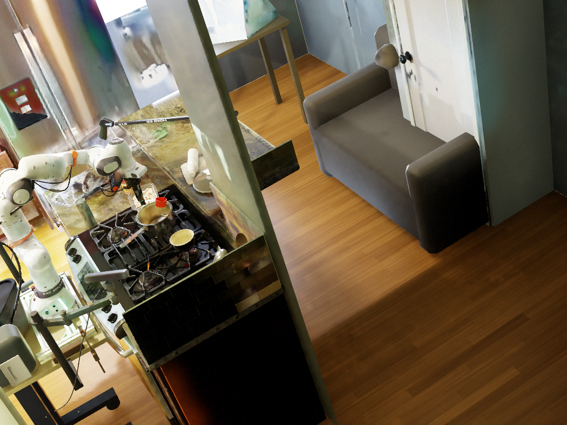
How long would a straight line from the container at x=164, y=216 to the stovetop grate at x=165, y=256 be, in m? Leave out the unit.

0.28

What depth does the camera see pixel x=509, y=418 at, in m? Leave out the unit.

3.73

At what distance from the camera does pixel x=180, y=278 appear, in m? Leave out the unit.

3.64

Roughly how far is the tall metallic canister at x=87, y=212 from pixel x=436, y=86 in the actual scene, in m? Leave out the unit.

2.03

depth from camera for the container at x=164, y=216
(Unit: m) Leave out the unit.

3.93

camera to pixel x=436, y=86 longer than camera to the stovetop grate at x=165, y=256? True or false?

true

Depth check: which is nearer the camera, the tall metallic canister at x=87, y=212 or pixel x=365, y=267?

tall metallic canister at x=87, y=212

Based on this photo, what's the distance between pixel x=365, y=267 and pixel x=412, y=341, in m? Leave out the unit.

0.67

